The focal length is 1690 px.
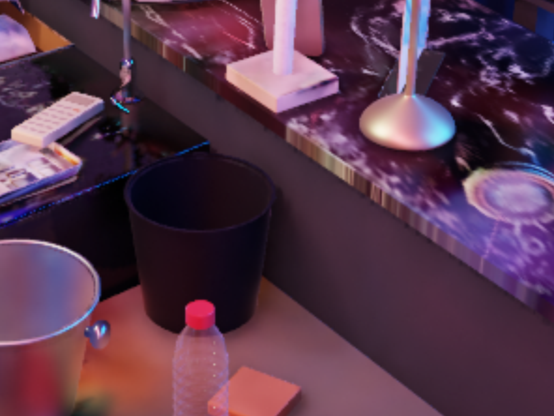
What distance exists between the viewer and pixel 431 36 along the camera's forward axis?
7.155 feet

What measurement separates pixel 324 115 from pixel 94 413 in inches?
17.22

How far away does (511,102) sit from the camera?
6.685 feet

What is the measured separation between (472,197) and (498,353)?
0.573 ft

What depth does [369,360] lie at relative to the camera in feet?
6.58

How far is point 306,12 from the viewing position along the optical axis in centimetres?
204.1

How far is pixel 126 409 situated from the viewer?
1919 mm

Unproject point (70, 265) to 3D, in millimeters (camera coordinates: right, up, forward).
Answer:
(-230, -64, 1895)

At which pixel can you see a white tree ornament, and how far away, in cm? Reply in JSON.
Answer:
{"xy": [281, 68], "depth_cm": 202.8}

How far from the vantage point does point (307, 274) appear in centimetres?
206.7

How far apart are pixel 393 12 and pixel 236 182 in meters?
0.34

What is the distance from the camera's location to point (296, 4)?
6.661ft

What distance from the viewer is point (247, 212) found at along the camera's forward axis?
2082 mm

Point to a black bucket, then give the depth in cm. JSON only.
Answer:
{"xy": [214, 246], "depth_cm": 194.8}

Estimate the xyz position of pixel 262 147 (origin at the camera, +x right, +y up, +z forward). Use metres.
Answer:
(-0.017, 0.074, 2.060)
